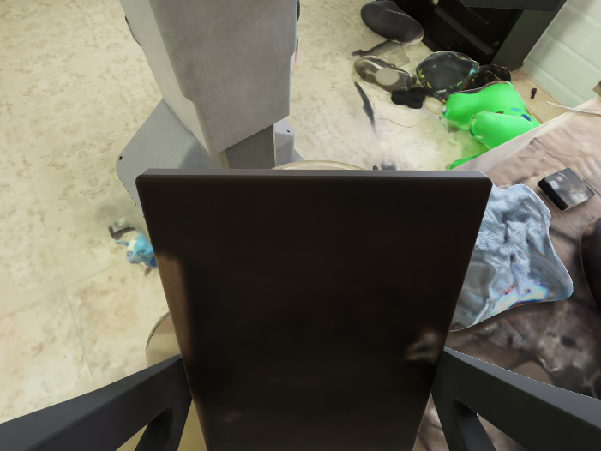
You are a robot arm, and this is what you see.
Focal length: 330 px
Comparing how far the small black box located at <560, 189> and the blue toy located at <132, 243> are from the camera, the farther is the blue toy.
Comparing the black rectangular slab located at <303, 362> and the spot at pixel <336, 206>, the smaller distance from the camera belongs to the spot at pixel <336, 206>.
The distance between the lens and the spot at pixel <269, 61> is 47.3 cm.
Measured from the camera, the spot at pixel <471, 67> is 145.4 cm away.
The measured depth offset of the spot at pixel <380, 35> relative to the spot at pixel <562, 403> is 169.0 cm.
